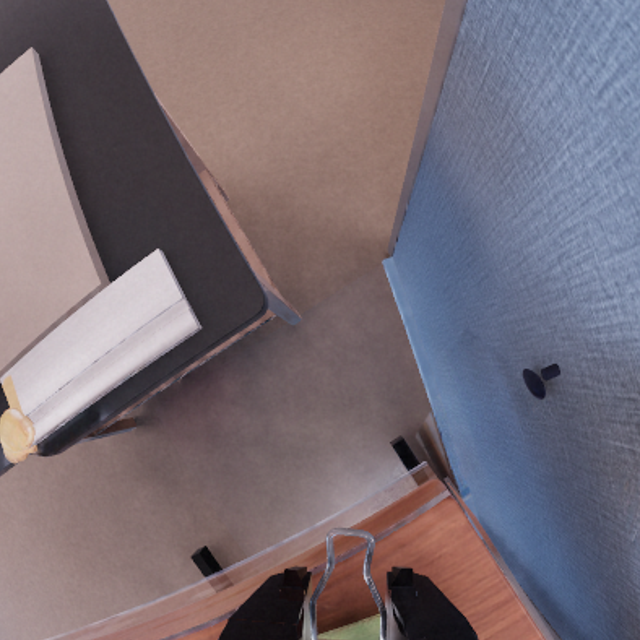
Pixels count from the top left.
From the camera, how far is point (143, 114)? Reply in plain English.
The range from the camera to point (143, 114) is 18.8 cm.
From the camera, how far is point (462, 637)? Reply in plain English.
The range from the camera to point (462, 637) is 6.5 cm.
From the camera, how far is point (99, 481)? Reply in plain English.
The range from the camera to point (99, 481) is 89.0 cm.
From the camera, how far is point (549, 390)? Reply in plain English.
The range from the camera to point (549, 390) is 30.1 cm.
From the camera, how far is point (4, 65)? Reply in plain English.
The range from the camera to point (4, 65) is 21.1 cm.
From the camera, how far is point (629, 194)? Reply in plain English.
The range from the camera to point (629, 194) is 14.7 cm.
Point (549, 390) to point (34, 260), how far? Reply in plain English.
The actual distance between point (549, 390) and point (34, 260) is close to 36.3 cm.
